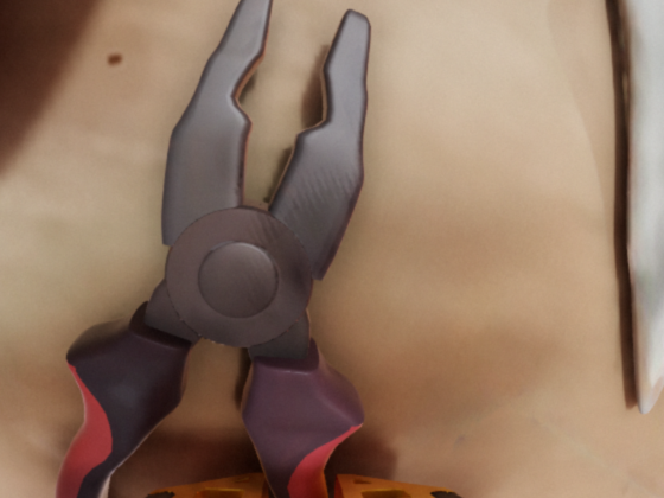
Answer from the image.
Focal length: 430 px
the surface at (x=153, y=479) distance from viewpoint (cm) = 10.7
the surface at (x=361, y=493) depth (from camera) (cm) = 8.7
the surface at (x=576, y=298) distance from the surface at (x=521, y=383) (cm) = 2.9
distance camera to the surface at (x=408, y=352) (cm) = 10.4
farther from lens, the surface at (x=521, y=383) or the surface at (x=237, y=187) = surface at (x=521, y=383)
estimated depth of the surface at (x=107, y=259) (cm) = 9.0
